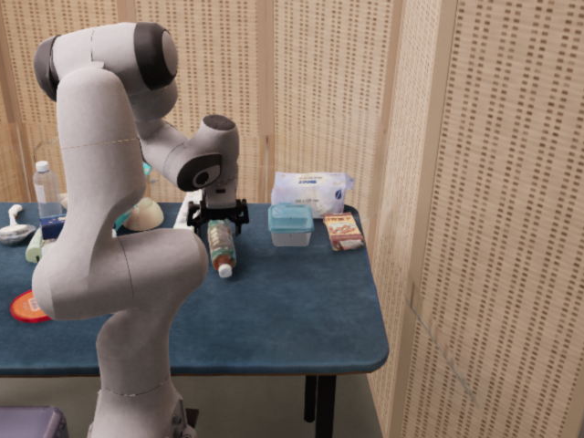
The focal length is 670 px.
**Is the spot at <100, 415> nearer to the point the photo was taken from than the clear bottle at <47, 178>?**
yes

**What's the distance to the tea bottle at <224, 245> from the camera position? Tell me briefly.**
1.62m from the camera.

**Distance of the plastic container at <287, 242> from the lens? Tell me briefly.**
Around 1.72m.

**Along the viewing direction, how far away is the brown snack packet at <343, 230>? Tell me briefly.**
1.75m from the camera.

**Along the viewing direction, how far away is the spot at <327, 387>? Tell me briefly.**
About 1.46m from the camera.

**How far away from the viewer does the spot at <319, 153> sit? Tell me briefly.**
2.29m.

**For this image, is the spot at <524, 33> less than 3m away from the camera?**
yes

